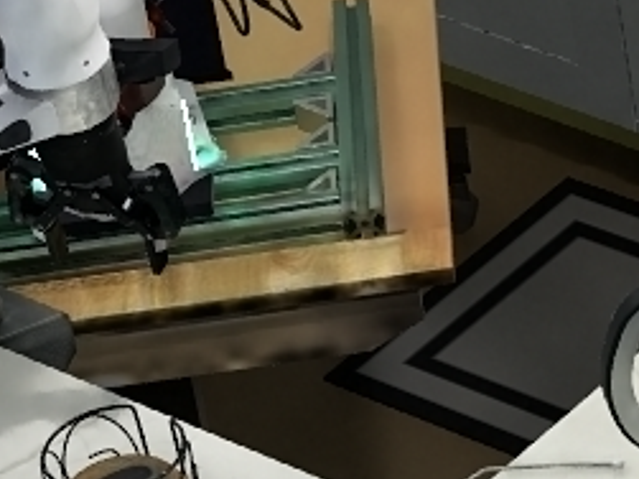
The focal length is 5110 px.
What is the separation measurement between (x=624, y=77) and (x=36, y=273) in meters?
1.241

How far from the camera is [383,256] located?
4799 mm

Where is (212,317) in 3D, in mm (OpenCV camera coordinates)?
(-101, 73, 4810)

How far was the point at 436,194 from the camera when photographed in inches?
191.58

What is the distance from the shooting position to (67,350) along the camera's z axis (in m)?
4.500

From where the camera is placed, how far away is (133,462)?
164.85 inches

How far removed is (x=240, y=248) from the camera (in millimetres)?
4829

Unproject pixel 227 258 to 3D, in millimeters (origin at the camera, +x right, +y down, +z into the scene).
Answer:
(-87, 18, 4833)

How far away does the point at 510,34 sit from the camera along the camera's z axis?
601.3 centimetres

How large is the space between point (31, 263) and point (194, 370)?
0.185 metres

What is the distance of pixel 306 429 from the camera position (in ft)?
18.997

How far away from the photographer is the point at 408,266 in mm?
4780

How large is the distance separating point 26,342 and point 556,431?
52.7 centimetres

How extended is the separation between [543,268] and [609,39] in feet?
0.932

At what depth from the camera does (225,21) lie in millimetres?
5163

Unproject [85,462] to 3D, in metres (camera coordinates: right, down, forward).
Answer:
(-0.196, 0.186, 4.264)
